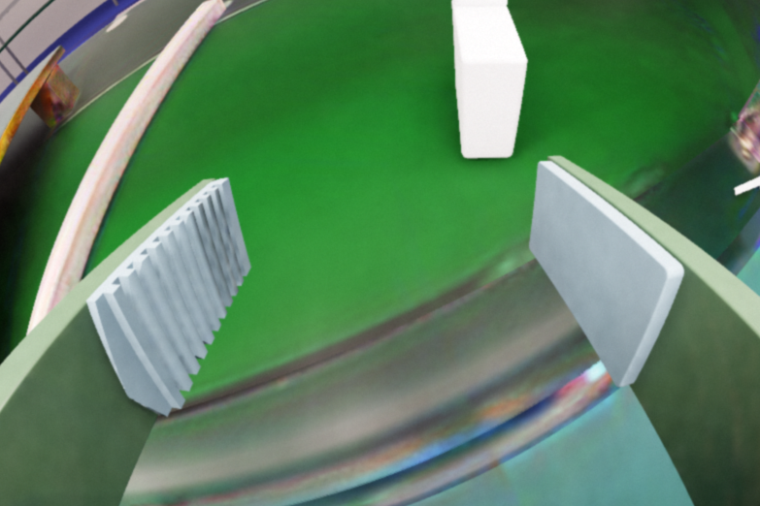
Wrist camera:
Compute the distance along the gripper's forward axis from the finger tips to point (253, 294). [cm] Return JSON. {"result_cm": 6}
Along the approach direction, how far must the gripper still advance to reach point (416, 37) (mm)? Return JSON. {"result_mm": 200}
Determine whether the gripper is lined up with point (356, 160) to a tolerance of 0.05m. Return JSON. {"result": true}
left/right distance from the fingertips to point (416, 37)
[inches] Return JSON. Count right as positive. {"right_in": 1}
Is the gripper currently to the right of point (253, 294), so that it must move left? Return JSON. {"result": true}
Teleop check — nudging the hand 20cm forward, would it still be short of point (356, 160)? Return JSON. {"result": false}
